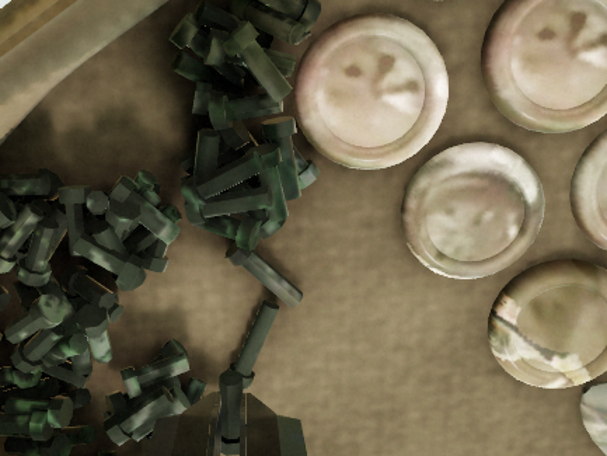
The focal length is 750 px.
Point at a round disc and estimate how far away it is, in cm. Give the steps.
Location: (464, 191)
Edges: (406, 243), (538, 177)
Span in the image = √((538 - 406)² + (243 - 177)²) = 148 px
True span ≈ 4.2 cm
Distance = focal length · true span / span in the image = 750 · 4.2 / 148 = 21.3 cm
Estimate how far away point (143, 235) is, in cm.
21.0
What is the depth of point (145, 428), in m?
0.226
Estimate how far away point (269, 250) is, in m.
0.230
